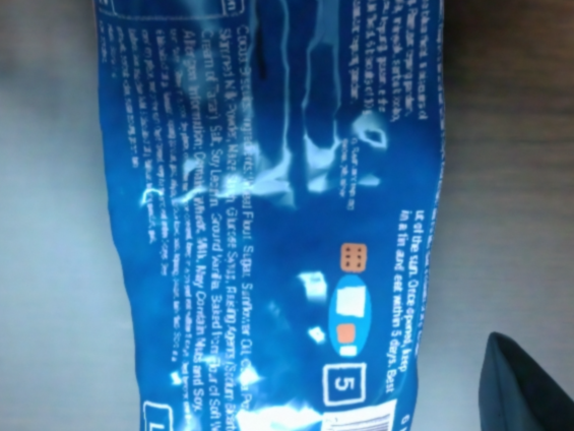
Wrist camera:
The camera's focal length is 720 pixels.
Between the point at (x=539, y=247) and the point at (x=310, y=191), the one that lies farther from the camera is the point at (x=539, y=247).
From where the picture was taken, the point at (x=480, y=72) is about 13.6 centimetres away.
Seen from the camera, the point at (x=501, y=191) lies at a depth of 14.6 centimetres.
From where the picture was taken, the point at (x=232, y=272) is about 13.2 centimetres away.
In this image, the depth of the point at (x=539, y=210) is roughly 14.8 centimetres.
From where the picture was taken, the point at (x=160, y=381) is about 13.7 centimetres away.
